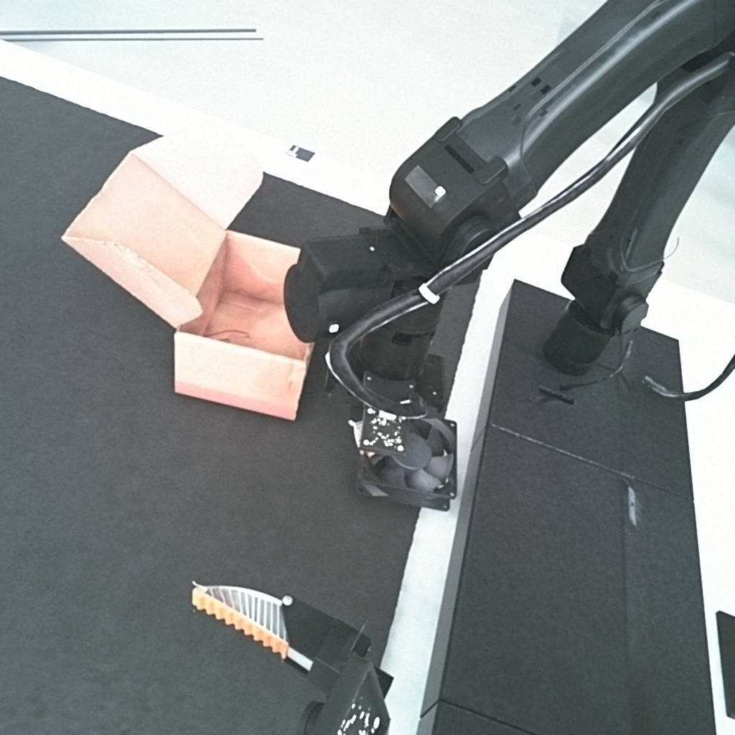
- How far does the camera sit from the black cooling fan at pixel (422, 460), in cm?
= 60.3
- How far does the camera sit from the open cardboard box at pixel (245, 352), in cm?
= 58.8
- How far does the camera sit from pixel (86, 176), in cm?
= 85.2
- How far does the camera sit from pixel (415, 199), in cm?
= 43.1
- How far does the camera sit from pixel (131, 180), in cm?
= 62.1
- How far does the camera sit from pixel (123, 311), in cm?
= 70.3
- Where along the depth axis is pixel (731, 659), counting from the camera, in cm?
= 58.6
